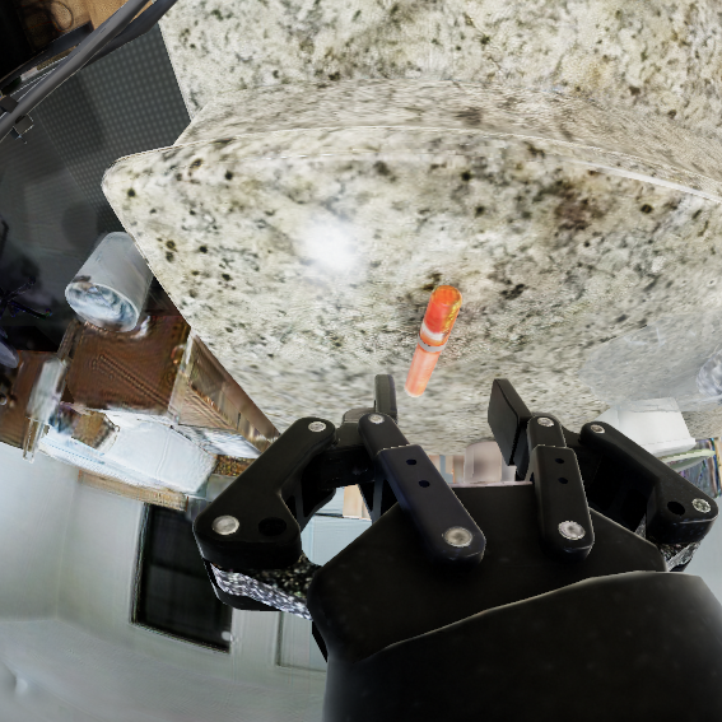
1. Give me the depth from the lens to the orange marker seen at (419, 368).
267 millimetres
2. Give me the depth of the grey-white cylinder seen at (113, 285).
1323 millimetres
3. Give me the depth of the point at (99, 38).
65 millimetres
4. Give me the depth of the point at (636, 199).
139 millimetres
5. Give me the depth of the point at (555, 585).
62 millimetres
